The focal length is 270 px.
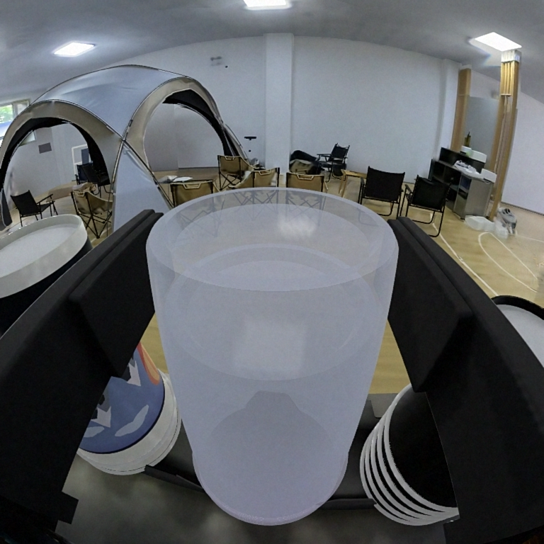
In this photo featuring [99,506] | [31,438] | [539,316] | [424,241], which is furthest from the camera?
[99,506]

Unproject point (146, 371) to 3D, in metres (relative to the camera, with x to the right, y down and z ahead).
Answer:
(-0.070, 0.055, 0.132)

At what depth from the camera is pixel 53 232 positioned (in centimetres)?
10.0

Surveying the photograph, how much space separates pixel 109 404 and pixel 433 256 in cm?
14.1

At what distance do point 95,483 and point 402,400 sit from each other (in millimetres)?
217

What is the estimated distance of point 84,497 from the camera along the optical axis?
113mm

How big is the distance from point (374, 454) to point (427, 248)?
0.13 metres

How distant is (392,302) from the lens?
0.07 m

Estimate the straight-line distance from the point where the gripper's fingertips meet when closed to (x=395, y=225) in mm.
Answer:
34

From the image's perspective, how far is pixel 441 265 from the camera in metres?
0.05

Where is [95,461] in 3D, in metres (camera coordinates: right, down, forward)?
(-0.109, 0.118, 0.114)

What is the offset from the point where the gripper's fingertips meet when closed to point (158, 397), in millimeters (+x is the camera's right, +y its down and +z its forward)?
(-68, 81, 63)

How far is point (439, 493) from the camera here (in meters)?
0.07

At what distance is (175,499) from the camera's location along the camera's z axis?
13.0 cm

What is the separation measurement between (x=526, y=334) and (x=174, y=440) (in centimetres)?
20.6

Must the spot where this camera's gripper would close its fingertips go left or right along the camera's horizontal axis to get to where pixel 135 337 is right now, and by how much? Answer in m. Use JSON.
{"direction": "left", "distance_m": 0.033}

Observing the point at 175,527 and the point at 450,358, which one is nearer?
the point at 450,358

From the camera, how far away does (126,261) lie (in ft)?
0.18

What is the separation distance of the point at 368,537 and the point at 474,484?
0.16 m

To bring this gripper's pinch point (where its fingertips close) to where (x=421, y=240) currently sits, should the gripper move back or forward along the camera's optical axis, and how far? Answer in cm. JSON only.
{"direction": "back", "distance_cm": 2.0}

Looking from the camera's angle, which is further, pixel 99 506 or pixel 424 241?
pixel 99 506

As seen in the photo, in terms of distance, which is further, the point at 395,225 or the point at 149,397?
the point at 149,397

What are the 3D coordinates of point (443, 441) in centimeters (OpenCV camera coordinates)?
(3.2, 3.2, 3.7)

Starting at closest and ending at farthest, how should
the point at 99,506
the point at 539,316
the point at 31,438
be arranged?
the point at 31,438, the point at 539,316, the point at 99,506

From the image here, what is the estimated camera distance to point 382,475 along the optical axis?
0.11 meters

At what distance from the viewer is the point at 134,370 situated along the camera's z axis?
0.12 meters

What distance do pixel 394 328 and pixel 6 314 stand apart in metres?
0.13
